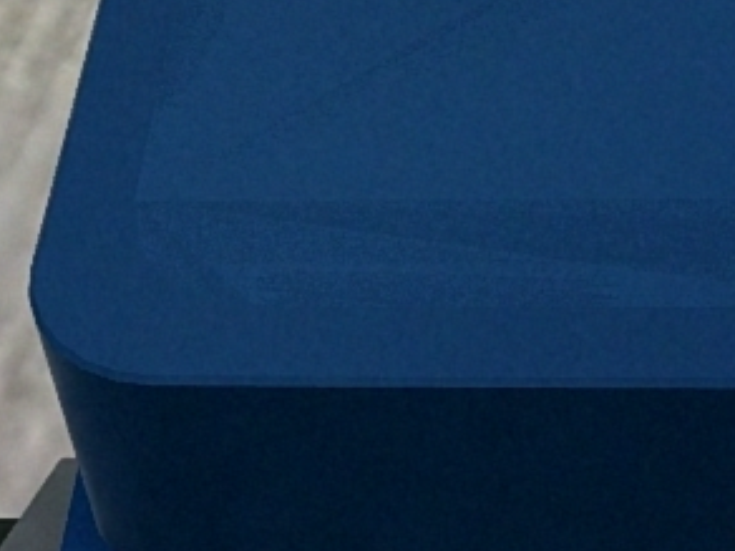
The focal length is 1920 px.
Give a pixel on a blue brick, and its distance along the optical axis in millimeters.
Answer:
(570, 147), 116 millimeters

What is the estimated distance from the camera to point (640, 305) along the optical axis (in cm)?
10.7

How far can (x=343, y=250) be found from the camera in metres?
0.112

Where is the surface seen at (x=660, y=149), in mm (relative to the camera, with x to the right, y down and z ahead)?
(18, -8, 115)

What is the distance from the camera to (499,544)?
4.57 inches

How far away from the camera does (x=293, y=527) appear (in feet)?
0.381

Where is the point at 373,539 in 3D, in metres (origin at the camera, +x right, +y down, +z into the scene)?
(0.000, 0.016, 0.117)

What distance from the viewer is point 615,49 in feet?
0.398

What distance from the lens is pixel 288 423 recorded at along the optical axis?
10.8 centimetres

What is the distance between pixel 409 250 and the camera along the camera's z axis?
11.1 cm

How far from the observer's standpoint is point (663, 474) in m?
0.110

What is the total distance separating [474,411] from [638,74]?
1.04 inches

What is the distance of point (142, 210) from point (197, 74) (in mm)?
12

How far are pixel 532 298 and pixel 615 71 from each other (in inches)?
0.77
